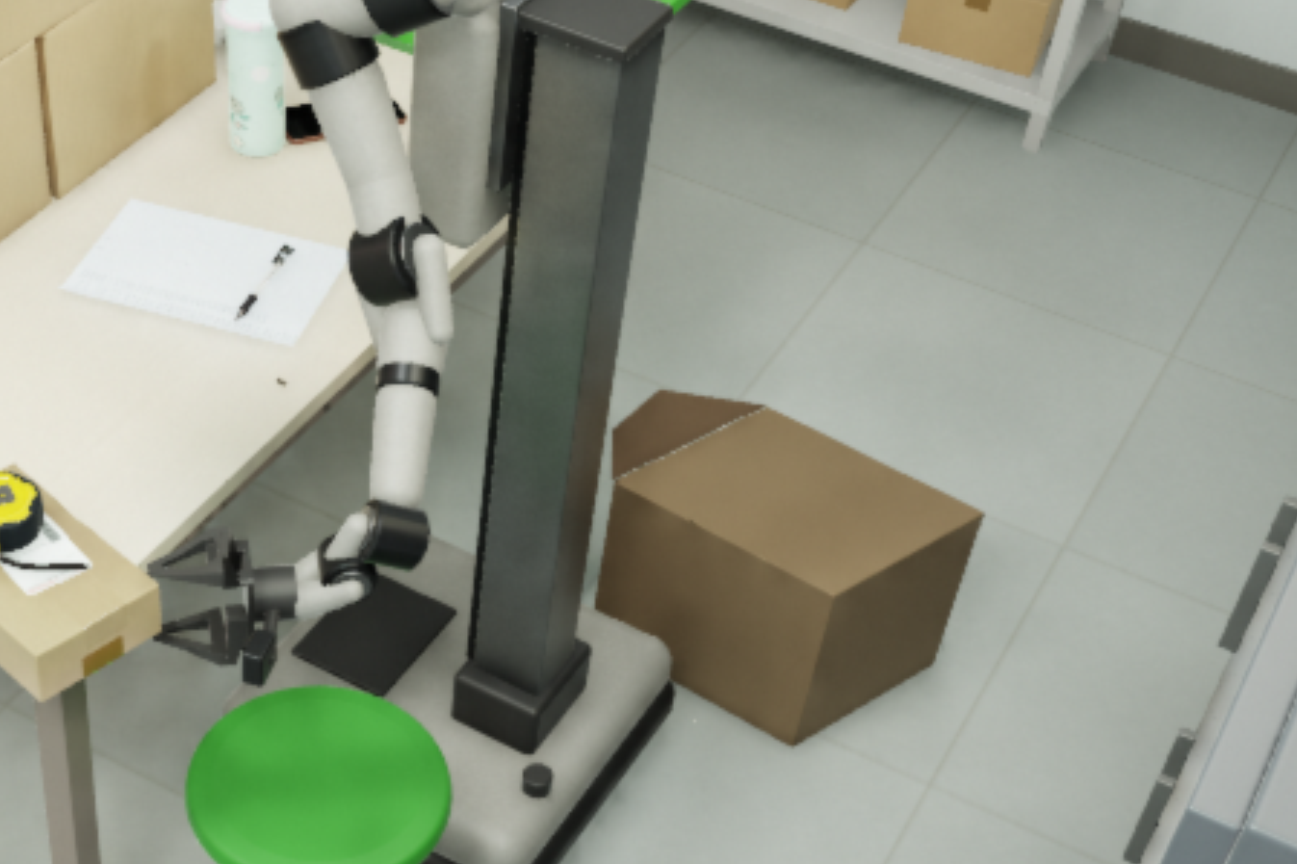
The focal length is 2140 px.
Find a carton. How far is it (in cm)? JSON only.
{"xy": [830, 562], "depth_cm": 291.9}
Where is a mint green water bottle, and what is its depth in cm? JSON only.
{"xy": [255, 33], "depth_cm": 265.7}
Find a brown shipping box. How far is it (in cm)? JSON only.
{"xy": [79, 637], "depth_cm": 207.2}
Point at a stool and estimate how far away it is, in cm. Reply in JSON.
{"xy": [333, 796], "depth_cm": 239.2}
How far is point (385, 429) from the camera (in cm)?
213.4
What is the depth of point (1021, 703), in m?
3.196
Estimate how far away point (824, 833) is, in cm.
299.6
